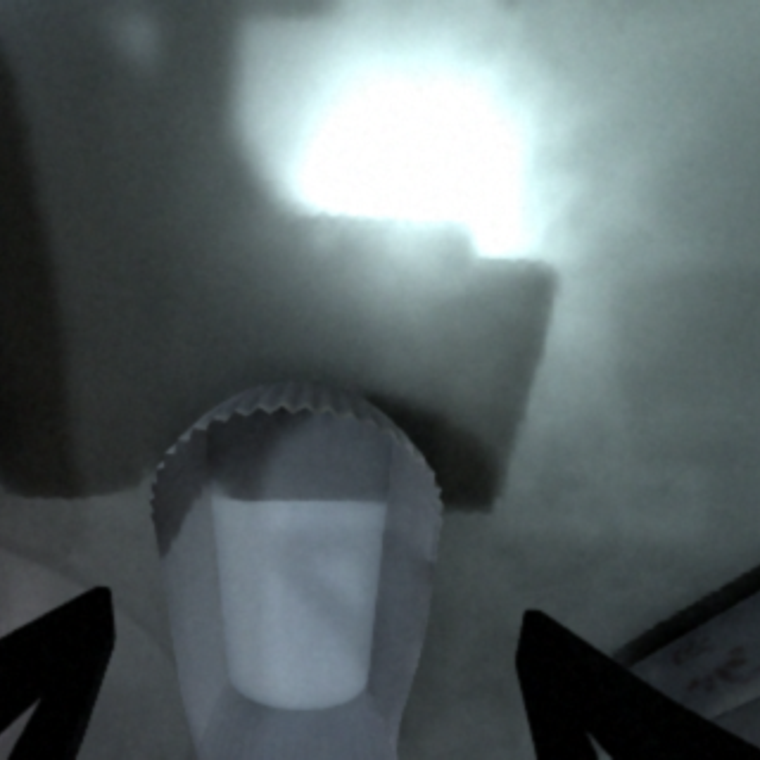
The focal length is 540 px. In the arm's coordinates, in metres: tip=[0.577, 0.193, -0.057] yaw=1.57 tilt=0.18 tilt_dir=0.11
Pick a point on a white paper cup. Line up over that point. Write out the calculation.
White paper cup: pixel (286, 518)
Going straight down, the gripper lands at: (318, 489)
Error right in the picture ~ -0.009 m
Error up in the picture ~ -0.010 m
Picture right, in the arm's axes = (cos(yaw), sin(yaw)) = (cos(1.57), sin(1.57)) = (0.001, 1.000)
Picture up, in the arm's axes = (-sin(yaw), cos(yaw)) = (-1.000, 0.001)
Move = error right * picture right + error up * picture up = -0.009 * (0.001, 1.000) + (-0.010) * (-1.000, 0.001) = (0.010, -0.009) m
Target = tip + move = (0.577, 0.193) + (0.010, -0.009) = (0.587, 0.184) m
Distance to move = sqrt(0.010**2 + (-0.009)**2) = 0.013 m
Lined up to begin with (within 0.02 m)? 0.013 < 0.02, so yes
